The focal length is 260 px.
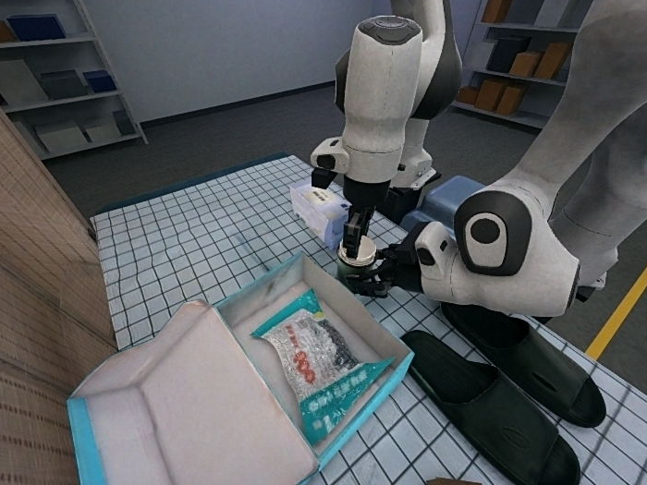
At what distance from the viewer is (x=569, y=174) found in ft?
1.185

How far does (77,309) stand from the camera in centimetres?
104.7

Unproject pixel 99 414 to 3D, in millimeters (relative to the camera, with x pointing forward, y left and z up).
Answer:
(365, 319, -243)

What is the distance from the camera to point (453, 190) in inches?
32.95

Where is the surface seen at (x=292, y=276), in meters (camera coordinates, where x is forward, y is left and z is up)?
(0.566, 0.068, -0.072)

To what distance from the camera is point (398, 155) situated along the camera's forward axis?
0.365 metres

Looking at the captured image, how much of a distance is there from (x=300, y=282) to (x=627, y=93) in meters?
0.544

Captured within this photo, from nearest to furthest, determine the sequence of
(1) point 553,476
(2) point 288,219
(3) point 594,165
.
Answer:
(1) point 553,476 < (3) point 594,165 < (2) point 288,219

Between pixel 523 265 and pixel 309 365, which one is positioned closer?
pixel 523 265

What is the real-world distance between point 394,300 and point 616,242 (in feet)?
1.440

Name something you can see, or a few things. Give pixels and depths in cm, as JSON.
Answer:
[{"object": "black sandal", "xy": [494, 417], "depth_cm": 37.9}]

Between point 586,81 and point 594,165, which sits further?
point 594,165

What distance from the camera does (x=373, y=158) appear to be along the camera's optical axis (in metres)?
0.351

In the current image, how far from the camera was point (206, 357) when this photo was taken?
1.348 feet

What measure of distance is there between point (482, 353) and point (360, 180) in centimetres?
39.5

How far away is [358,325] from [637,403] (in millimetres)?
465

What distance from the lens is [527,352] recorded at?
43.2 centimetres

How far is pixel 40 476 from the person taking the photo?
1.345ft
